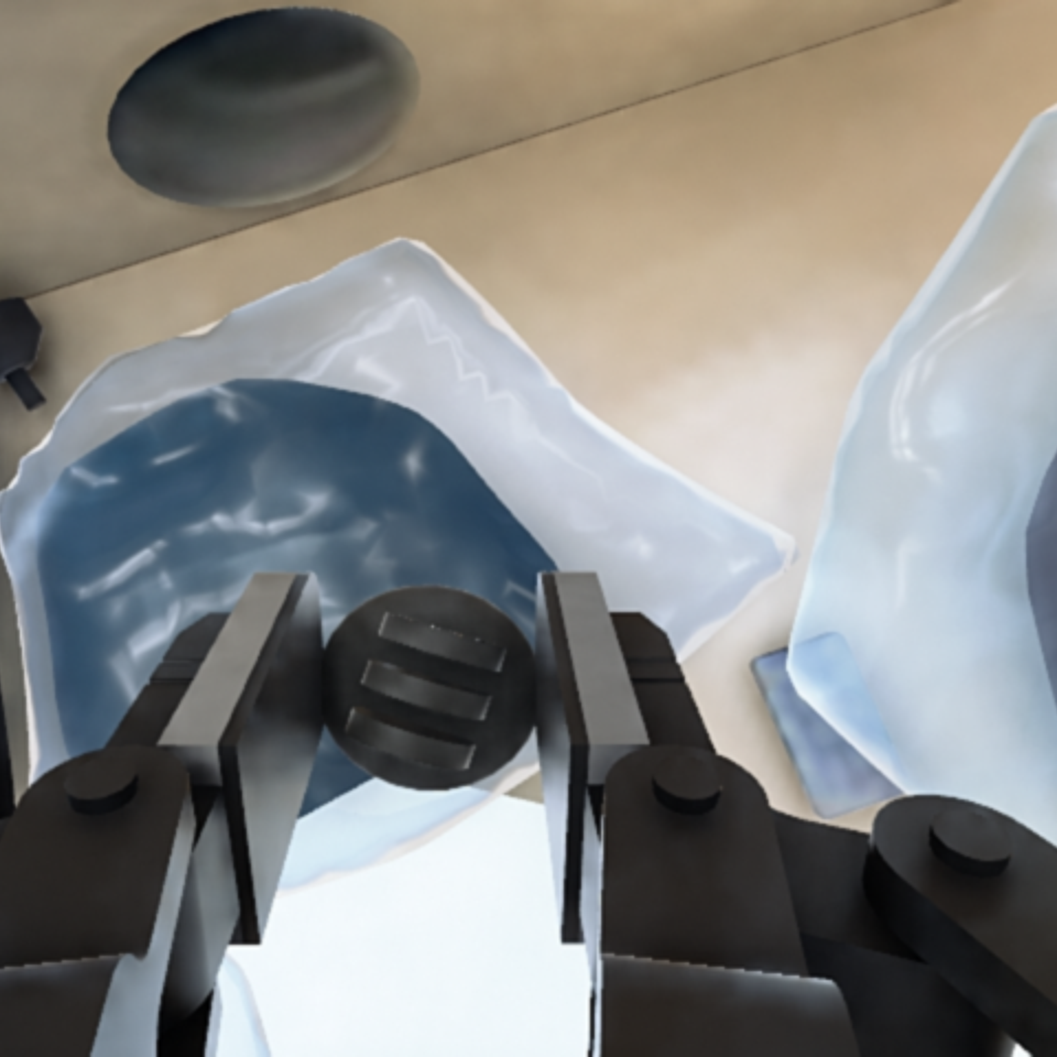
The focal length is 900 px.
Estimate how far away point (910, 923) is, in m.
0.059
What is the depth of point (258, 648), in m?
0.088
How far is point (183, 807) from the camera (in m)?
0.066
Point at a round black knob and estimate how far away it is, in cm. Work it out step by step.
Pixel: (406, 666)
Edge pixels: (429, 585), (429, 790)
Span in pixels = 790 - 585 = 205 px
Actual span ≈ 2.5 cm
Depth = focal length × actual span / span in pixels = 900 × 2.5 / 205 = 11.0 cm
